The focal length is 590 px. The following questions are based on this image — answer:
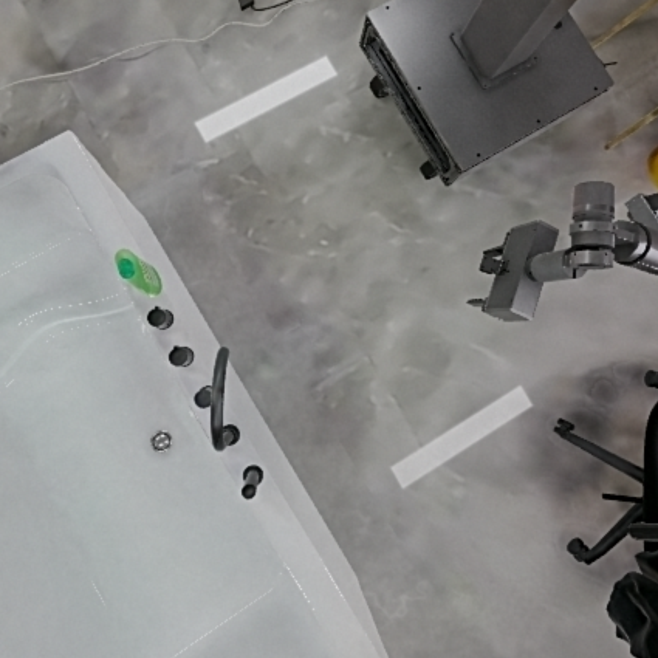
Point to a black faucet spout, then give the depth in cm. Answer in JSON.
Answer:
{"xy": [217, 414], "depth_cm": 107.6}

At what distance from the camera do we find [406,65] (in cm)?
155.3

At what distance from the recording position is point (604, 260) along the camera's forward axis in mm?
808

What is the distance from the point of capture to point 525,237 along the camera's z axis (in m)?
0.984

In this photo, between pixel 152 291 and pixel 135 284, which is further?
pixel 152 291

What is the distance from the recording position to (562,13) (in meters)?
1.324

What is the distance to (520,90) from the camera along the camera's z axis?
1577 millimetres

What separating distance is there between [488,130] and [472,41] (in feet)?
0.787

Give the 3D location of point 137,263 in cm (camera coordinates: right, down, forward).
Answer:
(-37.7, -13.2, 116.5)

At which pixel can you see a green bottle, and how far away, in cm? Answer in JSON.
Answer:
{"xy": [152, 288], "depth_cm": 126.2}

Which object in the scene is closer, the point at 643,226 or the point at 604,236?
the point at 604,236

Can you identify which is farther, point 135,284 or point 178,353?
point 178,353

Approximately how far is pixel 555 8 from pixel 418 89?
1.324 ft

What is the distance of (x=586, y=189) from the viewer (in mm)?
818

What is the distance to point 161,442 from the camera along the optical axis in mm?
1773

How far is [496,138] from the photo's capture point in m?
1.567

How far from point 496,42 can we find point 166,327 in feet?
3.493

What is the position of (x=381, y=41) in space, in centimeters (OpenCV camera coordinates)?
(14.6, -80.0, 156.4)

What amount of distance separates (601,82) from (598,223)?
1042mm
